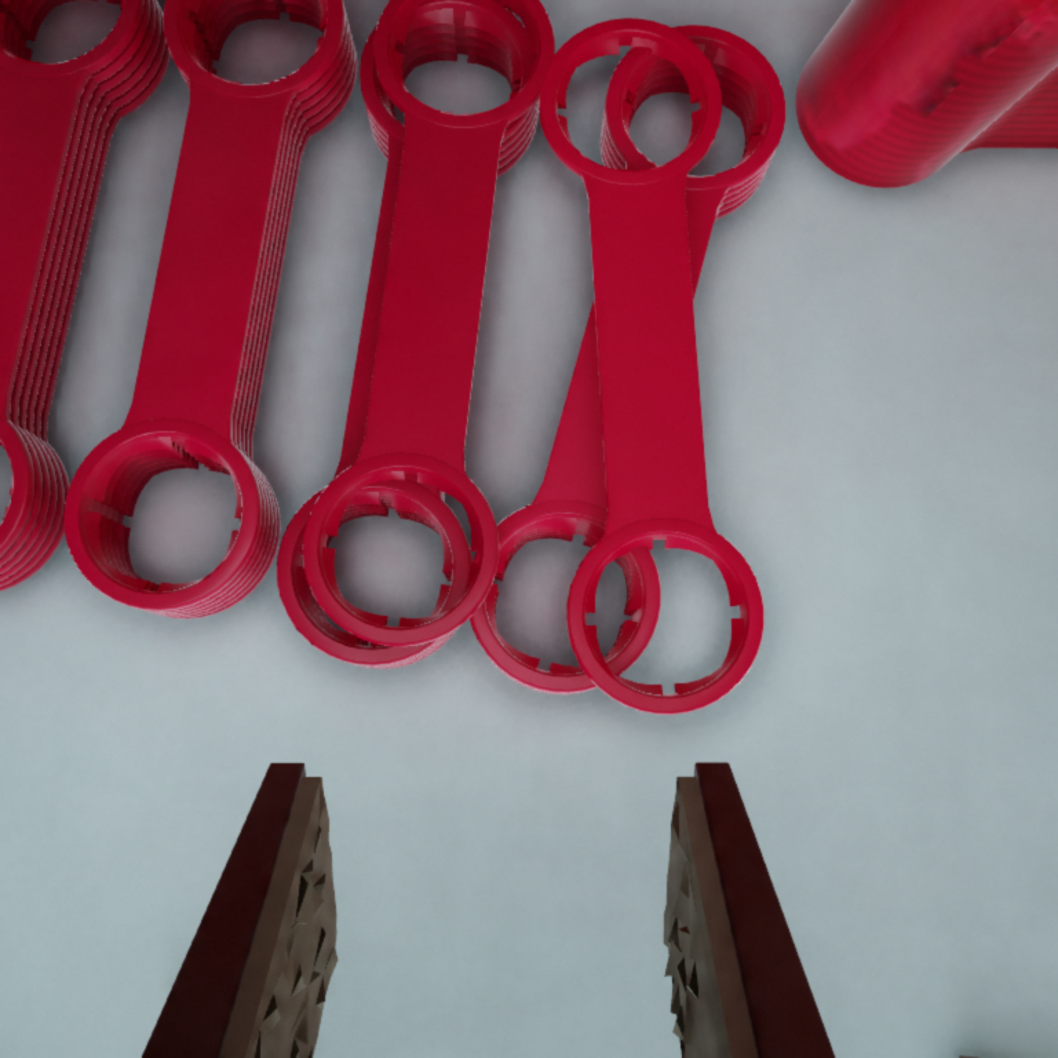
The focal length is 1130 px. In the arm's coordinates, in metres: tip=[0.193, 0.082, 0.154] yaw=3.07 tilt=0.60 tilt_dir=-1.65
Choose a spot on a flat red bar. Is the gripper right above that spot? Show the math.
Flat red bar: at (663, 357)
Spot straight below the gripper: (512, 789)
Gap right in the image: about 0.031 m
Gap up in the image: about 0.089 m
Image right, in the arm's axes = (cos(yaw), sin(yaw)) = (cos(3.07), sin(3.07)) = (-0.997, 0.072)
Image up, in the arm's axes = (-sin(yaw), cos(yaw)) = (-0.072, -0.997)
Move = gap right * image right + gap up * image up = 0.031 * (-0.997, 0.072) + 0.089 * (-0.072, -0.997) = (-0.037, -0.087) m
Goal = tip + move = (0.193, 0.082) + (-0.037, -0.087) = (0.156, -0.005) m
Distance to move = sqrt((-0.037)^2 + (-0.087)^2) = 0.095 m
Lined up (within 0.02 m)? 0.095 >= 0.02, so no
